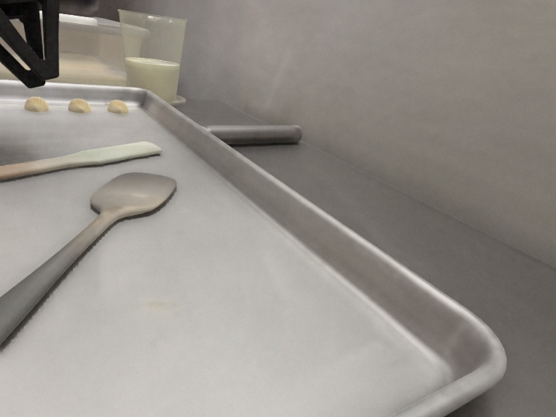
how much deeper in the frame is the metal bench scraper at pixel [288, 133] than the pastry brush at pixel [14, 171]
[A] 0.030 m
[B] 0.059 m
[C] 0.233 m
[D] 0.117 m
=> [C] 0.233 m
how far away is the dough mound at pixel [79, 106] from the camera in this shot
[A] 0.552 m
[B] 1.031 m
[C] 1.927 m
=> [A] 0.552 m
Estimate how far from the lens the spot at [339, 356] is.
[A] 0.570 m
[B] 0.332 m
[C] 0.193 m
=> [C] 0.193 m
What distance is the spot at [55, 87] from the camera at?
[A] 0.822 m
[B] 0.587 m
[C] 1.150 m
=> [B] 0.587 m
Of the two, the spot at [313, 350] and the grey long-handled spatula at pixel [141, 193], which one is farther back?
[A] the grey long-handled spatula at pixel [141, 193]
[B] the spot at [313, 350]
=> [A] the grey long-handled spatula at pixel [141, 193]
How much farther from the camera is the spot at [298, 75] than the spot at [515, 148]?
[A] 0.139 m
[B] 0.068 m
[C] 0.281 m
=> [C] 0.281 m
